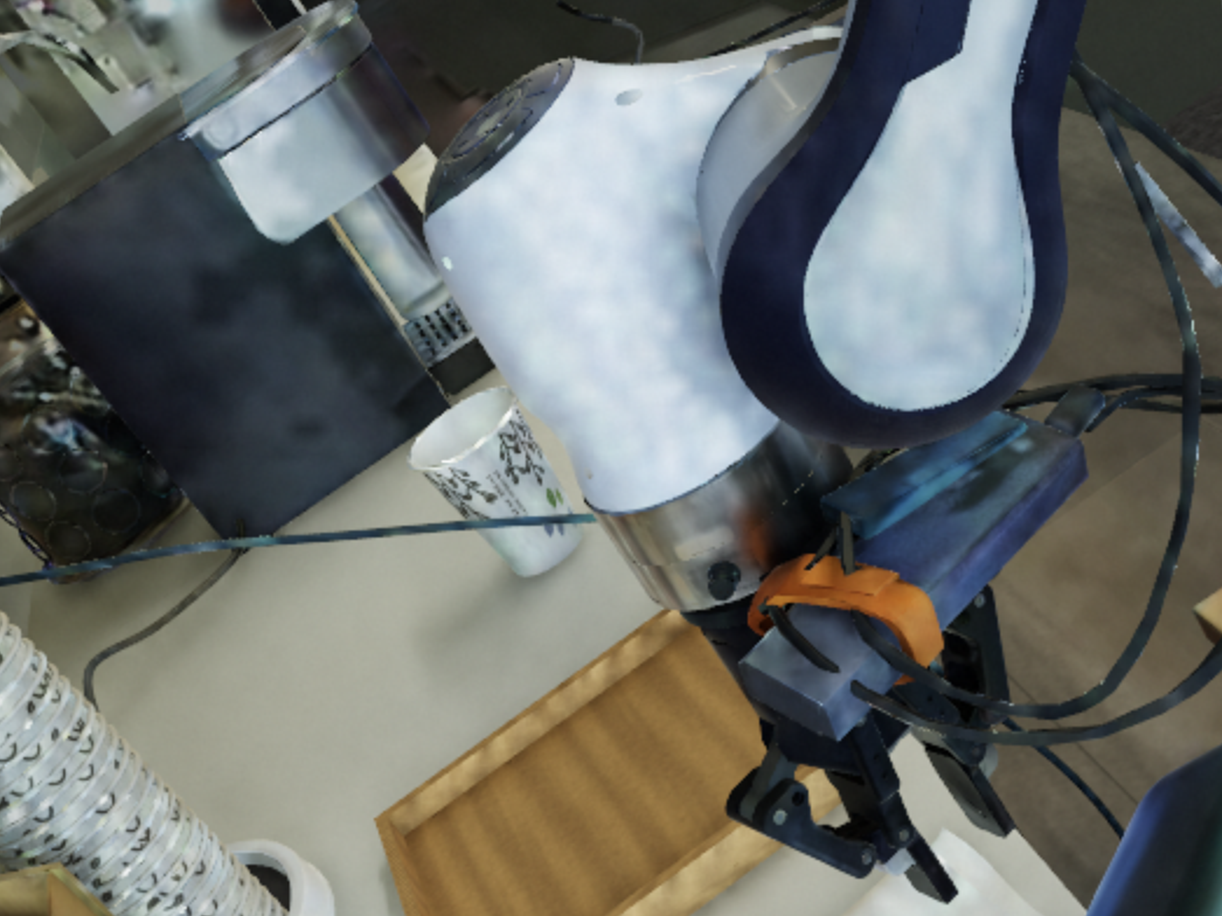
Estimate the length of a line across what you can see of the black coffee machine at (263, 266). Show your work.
True size ≈ 35.7 cm
Opposite edges: (156, 106), (387, 452)
Apparent size = √((387 − 156)² + (452 − 106)²) = 416 px
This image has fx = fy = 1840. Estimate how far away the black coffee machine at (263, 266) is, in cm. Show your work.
Depth = focal length × true size / apparent size = 1840 × 35.7 / 416 = 157.9 cm
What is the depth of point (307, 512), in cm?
162.4
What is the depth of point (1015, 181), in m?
0.504
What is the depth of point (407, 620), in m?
1.347
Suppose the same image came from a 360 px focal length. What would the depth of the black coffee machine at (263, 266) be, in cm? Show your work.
Depth = focal length × true size / apparent size = 360 × 35.7 / 416 = 30.9 cm
